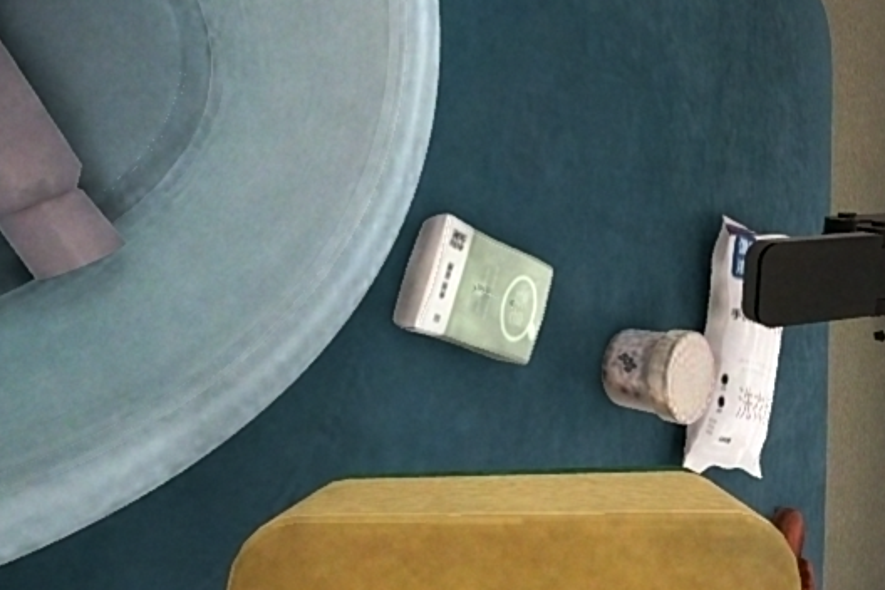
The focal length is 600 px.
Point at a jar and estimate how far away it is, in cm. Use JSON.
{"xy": [622, 349], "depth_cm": 36.7}
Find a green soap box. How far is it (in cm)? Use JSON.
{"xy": [500, 280], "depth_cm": 28.6}
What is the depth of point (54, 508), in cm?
11.9
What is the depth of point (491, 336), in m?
0.283
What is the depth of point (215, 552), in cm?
22.5
